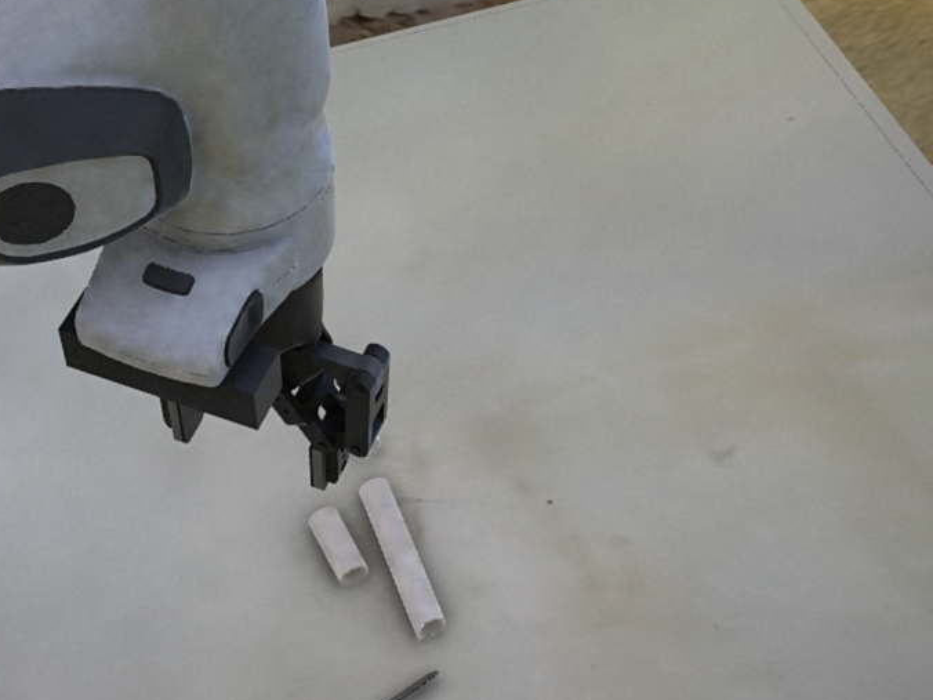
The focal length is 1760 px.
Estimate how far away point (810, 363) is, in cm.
119.1
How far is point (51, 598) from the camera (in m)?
1.076
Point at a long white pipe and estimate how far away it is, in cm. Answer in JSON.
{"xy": [403, 562], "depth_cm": 107.0}
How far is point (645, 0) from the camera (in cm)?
141.0
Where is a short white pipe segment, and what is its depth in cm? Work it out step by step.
Pixel: (347, 555)
Edges: (318, 509), (357, 582)
Size in the image = sqrt((357 - 318)**2 + (582 - 509)**2) = 83 px
True size ~ 5.2 cm
Distance = focal length * true size / size in the image = 1760 * 5.2 / 83 = 110.3 cm
